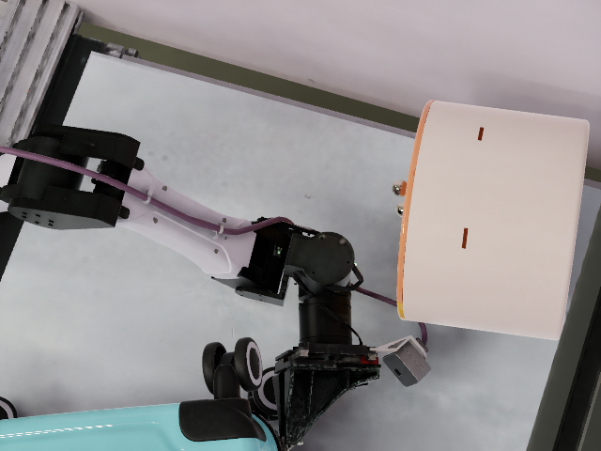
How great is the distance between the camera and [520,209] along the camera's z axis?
52.53 inches

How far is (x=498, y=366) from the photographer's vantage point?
1.554m

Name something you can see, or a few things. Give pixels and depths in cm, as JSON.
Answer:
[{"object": "white small cabinet", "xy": [498, 199], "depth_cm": 133.9}]

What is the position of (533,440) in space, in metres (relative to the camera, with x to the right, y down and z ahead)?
(0.092, 0.085, 0.541)

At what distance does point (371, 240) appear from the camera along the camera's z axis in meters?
1.618

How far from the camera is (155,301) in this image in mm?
1632

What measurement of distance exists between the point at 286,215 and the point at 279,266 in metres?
0.166

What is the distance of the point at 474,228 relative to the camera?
1.342 metres

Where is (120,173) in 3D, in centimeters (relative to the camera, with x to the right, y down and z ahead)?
(-17.8, -5.2, 135.5)

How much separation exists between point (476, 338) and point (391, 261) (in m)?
0.135

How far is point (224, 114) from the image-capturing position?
1.691 m

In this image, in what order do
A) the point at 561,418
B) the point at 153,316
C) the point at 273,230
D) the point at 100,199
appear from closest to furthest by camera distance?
the point at 561,418
the point at 100,199
the point at 273,230
the point at 153,316

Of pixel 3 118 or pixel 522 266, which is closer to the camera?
pixel 522 266

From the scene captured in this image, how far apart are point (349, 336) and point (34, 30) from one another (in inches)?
24.58

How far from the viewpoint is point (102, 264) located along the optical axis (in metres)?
1.655

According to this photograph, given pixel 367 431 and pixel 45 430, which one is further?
pixel 367 431

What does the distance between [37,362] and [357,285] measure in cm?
44.4

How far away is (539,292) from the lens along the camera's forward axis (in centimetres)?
135.2
